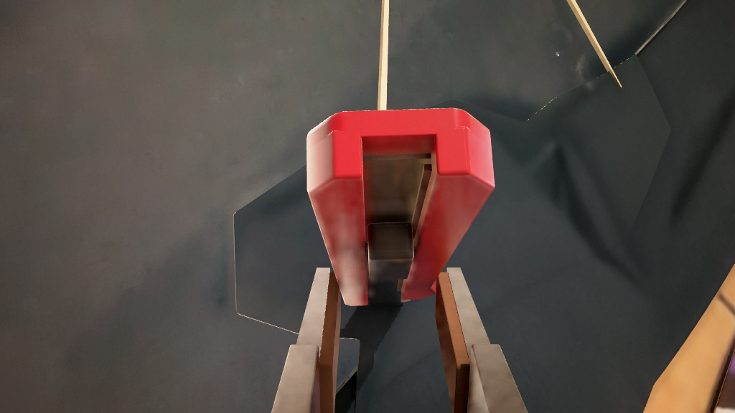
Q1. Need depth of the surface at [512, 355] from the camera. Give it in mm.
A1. 274 mm

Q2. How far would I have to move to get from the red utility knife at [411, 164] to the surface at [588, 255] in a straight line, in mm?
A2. 236 mm

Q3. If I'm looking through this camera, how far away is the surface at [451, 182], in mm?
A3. 100 mm

